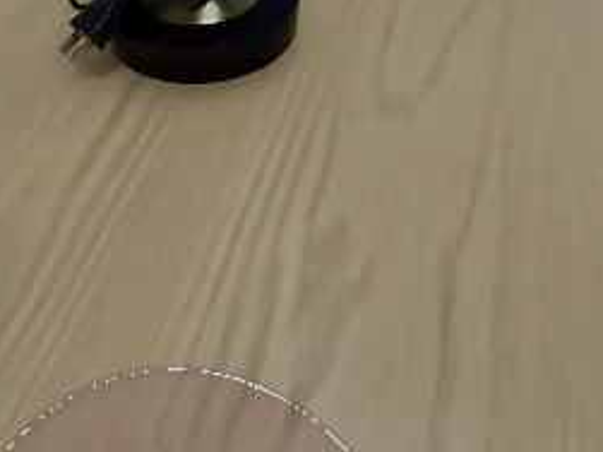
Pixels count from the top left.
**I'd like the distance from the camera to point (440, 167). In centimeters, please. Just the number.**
32.0

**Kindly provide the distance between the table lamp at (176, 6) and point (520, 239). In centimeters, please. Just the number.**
22.3

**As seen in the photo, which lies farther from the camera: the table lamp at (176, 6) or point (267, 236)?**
table lamp at (176, 6)

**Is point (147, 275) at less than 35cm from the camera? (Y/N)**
Y

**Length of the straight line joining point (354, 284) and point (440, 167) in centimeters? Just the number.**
8.8

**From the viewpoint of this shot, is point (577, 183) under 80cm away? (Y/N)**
Y

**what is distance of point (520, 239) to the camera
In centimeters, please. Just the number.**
29.6

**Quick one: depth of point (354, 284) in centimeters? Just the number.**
27.1

